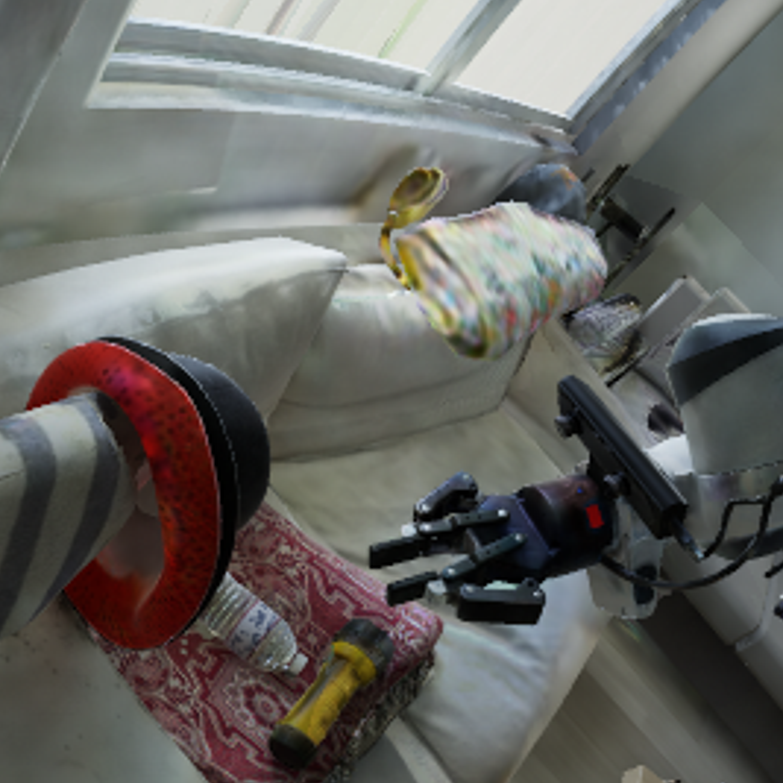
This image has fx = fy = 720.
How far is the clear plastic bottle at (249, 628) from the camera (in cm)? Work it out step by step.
Physical size ≈ 6.7 cm
Opposite edges: (231, 650), (268, 607)
Apparent size = sqrt((268 - 231)^2 + (650 - 607)^2) = 57 px
Distance = focal length * physical size / apparent size = 720 * 6.7 / 57 = 84.6 cm
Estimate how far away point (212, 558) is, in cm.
43.6
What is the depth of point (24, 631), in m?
0.507
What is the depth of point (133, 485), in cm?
41.6
